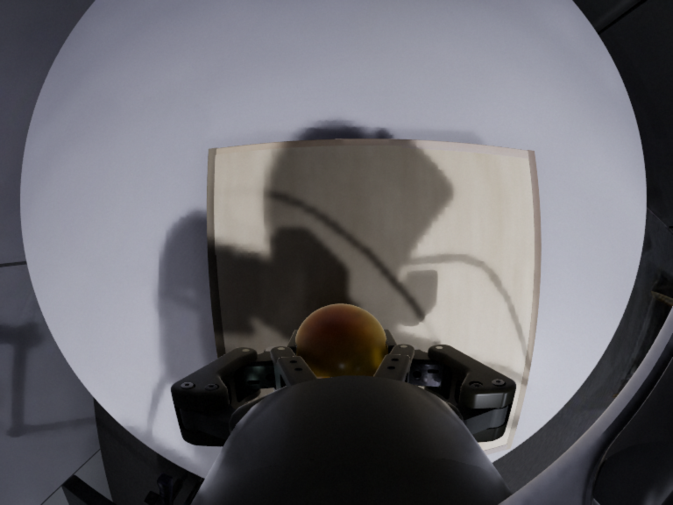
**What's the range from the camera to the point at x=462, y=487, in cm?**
2.9 cm

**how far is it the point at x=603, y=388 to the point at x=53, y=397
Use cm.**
285.8 cm

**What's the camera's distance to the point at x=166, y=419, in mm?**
275 mm

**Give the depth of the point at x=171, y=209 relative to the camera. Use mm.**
263 mm

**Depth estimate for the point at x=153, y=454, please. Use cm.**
106.0 cm

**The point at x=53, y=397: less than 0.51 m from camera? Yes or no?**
no

